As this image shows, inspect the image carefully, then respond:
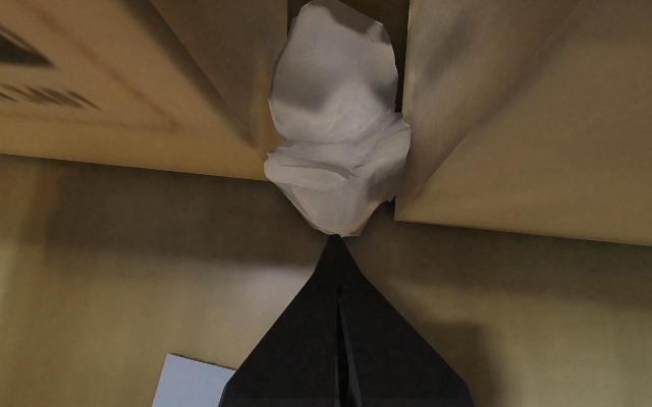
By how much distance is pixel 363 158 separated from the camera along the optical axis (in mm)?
124

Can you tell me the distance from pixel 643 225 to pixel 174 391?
0.698 ft

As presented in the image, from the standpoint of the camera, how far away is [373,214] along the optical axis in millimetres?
149

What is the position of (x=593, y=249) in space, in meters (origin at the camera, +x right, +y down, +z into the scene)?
(0.133, 0.023, 0.138)

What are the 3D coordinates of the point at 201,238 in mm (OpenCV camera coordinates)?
(-68, 19, 152)

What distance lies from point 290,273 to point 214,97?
97mm

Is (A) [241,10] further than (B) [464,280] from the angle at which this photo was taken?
No

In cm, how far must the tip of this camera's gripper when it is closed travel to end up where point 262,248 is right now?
4.7

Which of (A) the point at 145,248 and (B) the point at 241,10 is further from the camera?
(A) the point at 145,248

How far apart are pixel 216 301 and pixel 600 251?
0.640ft

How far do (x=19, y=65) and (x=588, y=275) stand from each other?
0.745 ft

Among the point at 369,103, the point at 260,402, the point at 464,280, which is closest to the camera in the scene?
the point at 260,402

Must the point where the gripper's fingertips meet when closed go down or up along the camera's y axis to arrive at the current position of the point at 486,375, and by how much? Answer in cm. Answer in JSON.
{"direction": "down", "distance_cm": 6.3}

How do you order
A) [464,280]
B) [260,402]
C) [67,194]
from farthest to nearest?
[67,194] → [464,280] → [260,402]

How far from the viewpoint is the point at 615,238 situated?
0.129 metres

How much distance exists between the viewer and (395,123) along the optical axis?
0.401 ft

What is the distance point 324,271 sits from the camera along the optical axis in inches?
3.39

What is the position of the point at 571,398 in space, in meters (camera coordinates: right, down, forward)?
(0.111, 0.088, 0.126)

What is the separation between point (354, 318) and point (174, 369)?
122 mm

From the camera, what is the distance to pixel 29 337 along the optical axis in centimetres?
14.7

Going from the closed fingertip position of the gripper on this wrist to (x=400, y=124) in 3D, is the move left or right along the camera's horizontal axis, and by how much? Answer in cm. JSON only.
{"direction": "right", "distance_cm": 3.0}

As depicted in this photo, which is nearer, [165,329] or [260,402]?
[260,402]

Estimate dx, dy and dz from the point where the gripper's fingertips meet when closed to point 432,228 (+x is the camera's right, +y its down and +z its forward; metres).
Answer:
(0.052, -0.005, 0.023)

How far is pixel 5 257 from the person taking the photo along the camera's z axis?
15.7cm

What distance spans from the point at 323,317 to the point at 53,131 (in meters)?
0.138

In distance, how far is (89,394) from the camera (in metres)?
0.140

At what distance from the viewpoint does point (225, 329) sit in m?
0.142
